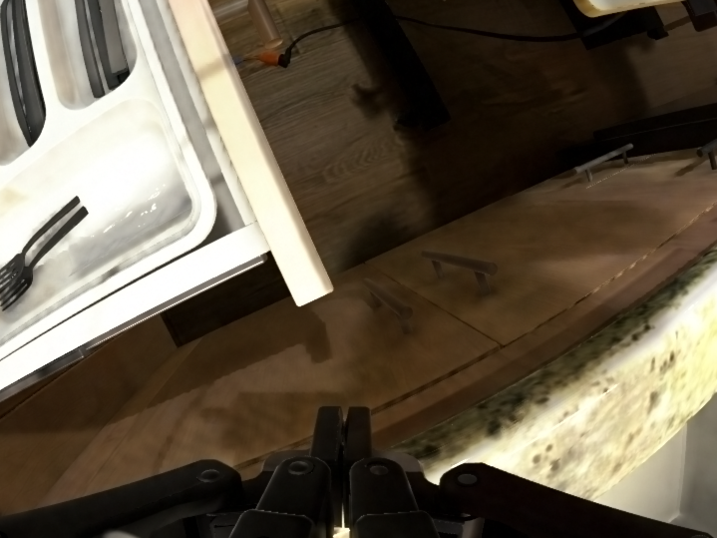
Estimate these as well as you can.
Prompt: What's the camera depth reading for the cabinet door @ (x=510, y=267)? Use a full sentence.
Response: The camera is separated from the cabinet door @ (x=510, y=267) by 42.7 centimetres.

Prompt: Checking: how far is the knife @ (x=115, y=46) from my camera right now? Use a full sentence.
Response: The knife @ (x=115, y=46) is at a depth of 19.8 centimetres.

Prompt: Verify: the fork @ (x=80, y=217) has smaller depth from the camera than point (x=510, y=394).
Response: No.

Prompt: Estimate how far from the lens point (x=236, y=148) is. Use a full sentence.
Response: The picture puts point (x=236, y=148) at a depth of 16.0 centimetres.

Prompt: At what distance from the camera does point (x=676, y=213) appear? Use a full sentence.
Response: The depth at point (x=676, y=213) is 32.8 centimetres.

Prompt: Which one is more distant from the lens: point (x=622, y=432) or point (x=442, y=283)? Use a full sentence.
Response: Of point (x=622, y=432) and point (x=442, y=283), the more remote from the camera is point (x=442, y=283).

